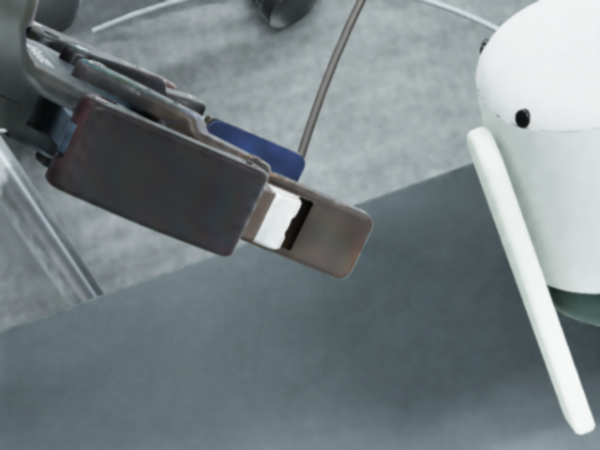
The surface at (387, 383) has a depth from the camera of 91.4 cm.
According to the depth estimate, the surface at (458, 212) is 94.6 cm from the camera.
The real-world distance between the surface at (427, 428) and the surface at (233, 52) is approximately 97.5 cm.
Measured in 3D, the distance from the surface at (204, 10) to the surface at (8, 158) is 27.7 cm.
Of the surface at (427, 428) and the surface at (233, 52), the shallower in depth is the surface at (427, 428).
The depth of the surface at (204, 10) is 186.3 cm.
